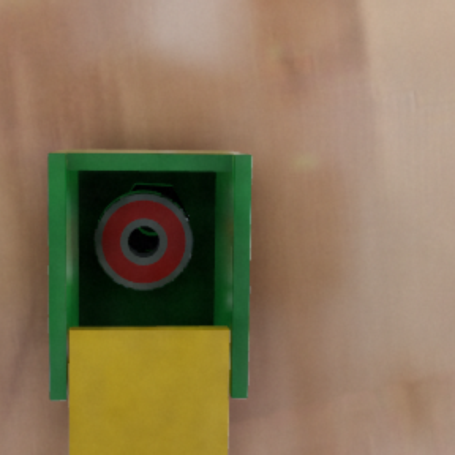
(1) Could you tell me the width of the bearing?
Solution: 1.9 cm.
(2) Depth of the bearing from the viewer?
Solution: 16.9 cm.
